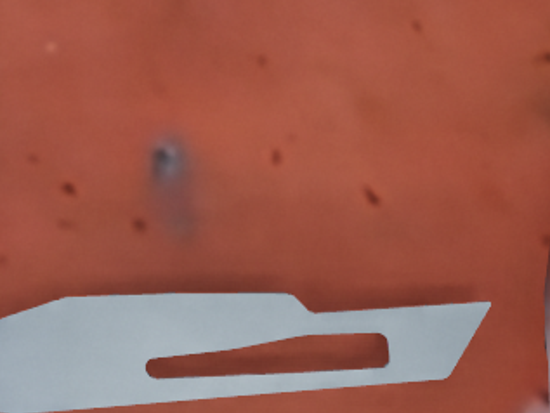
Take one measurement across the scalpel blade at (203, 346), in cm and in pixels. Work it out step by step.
Physical size ≈ 1.1 cm
Endpoints: (199, 291), (208, 398)
Size in pixels = √((208 − 199)² + (398 − 291)²) = 107 px
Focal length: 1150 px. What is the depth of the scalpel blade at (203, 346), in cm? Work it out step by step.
Depth = focal length × physical size ÷ size in pixels = 1150 × 1.1 ÷ 107 = 11.8 cm
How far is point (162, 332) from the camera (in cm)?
12.0
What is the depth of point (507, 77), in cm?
11.9
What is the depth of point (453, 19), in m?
0.12
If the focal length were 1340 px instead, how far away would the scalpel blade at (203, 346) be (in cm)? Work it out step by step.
Depth = focal length × physical size ÷ size in pixels = 1340 × 1.1 ÷ 107 = 13.8 cm
